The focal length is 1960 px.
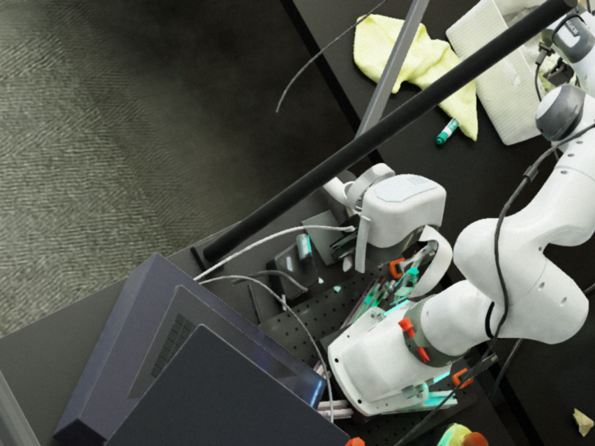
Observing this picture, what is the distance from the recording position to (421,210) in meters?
3.332

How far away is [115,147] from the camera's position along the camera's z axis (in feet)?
14.203

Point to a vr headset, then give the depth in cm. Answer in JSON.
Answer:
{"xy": [409, 210], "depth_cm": 330.5}

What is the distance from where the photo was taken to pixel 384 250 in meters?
3.329

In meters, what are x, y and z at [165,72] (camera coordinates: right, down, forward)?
(-0.304, -0.348, 4.506)

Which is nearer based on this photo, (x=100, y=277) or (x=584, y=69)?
(x=584, y=69)

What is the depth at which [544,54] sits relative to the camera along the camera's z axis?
12.343 feet

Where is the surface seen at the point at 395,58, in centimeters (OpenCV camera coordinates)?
(15.8, -26.3, 314.0)

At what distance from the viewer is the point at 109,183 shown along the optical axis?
4279 mm

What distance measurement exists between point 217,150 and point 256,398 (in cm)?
162.9

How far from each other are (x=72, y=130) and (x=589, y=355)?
1.239 meters

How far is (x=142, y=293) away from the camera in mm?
3084

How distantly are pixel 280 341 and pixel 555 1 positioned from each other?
91.6cm

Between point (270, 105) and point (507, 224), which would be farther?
point (270, 105)

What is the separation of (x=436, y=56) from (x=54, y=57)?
92.7 centimetres

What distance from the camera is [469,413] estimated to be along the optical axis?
3536 mm

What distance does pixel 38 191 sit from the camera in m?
4.159

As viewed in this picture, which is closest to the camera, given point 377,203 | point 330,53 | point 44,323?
point 44,323
